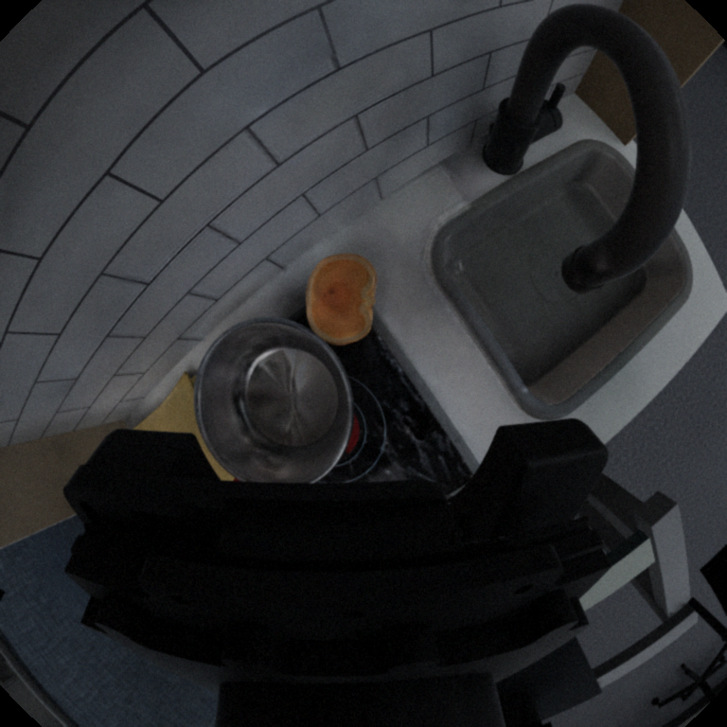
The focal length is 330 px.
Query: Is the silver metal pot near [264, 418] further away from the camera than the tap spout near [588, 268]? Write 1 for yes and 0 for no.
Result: 1
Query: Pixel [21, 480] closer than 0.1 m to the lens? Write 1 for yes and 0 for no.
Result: 0
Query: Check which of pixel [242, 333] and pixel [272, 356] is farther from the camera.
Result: pixel [272, 356]
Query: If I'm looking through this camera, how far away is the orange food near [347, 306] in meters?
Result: 0.222
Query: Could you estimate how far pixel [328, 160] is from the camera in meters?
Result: 0.167
